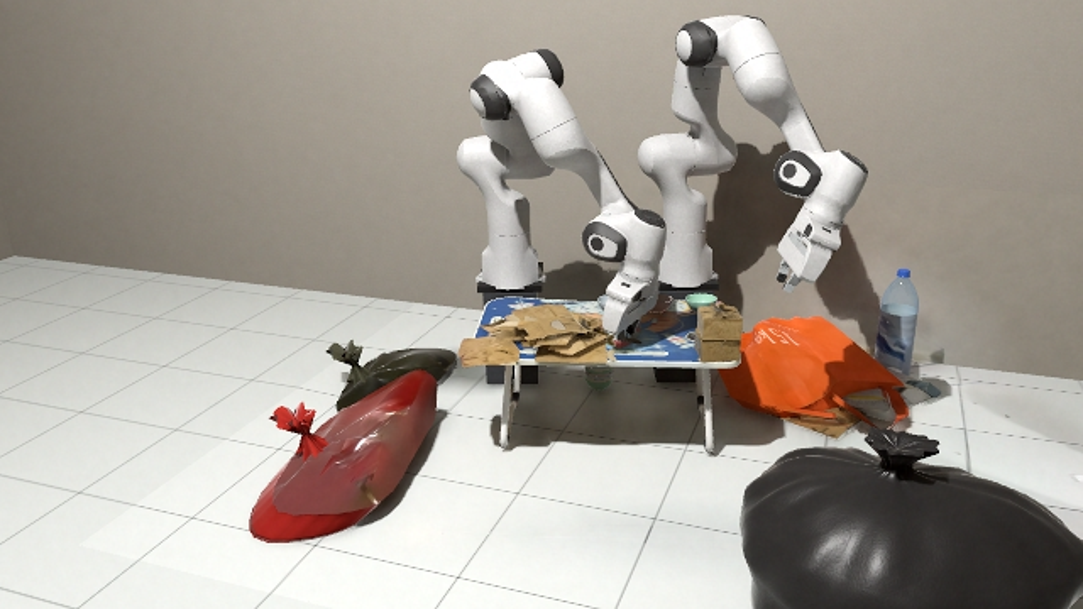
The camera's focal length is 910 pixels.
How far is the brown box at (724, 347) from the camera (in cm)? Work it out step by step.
Physical span ≈ 9.6 cm
Edge pixels: (695, 344), (741, 349)
Span in pixels = √((741 - 695)² + (349 - 344)²) = 46 px
Distance from the camera = focal length × physical span / span in pixels = 910 × 9.6 / 46 = 189.9 cm
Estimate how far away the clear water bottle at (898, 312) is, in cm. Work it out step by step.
Physical span ≈ 24.3 cm
Edge pixels: (891, 368), (903, 277)
Span in pixels = √((903 - 891)² + (368 - 277)²) = 92 px
Distance from the camera = focal length × physical span / span in pixels = 910 × 24.3 / 92 = 240.4 cm
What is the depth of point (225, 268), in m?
3.335
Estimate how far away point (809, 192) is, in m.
1.850
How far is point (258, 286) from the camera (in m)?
3.284
